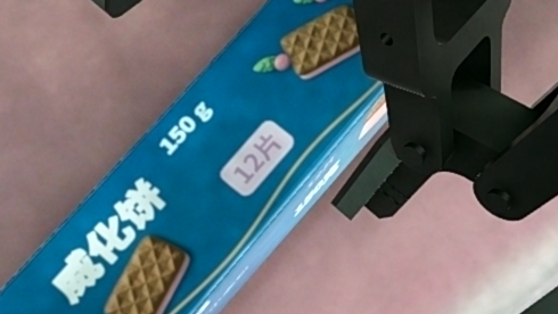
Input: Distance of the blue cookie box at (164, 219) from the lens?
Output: ~22.2 cm
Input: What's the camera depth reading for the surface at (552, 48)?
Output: ~29.8 cm
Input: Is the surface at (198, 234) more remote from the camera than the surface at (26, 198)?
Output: nope
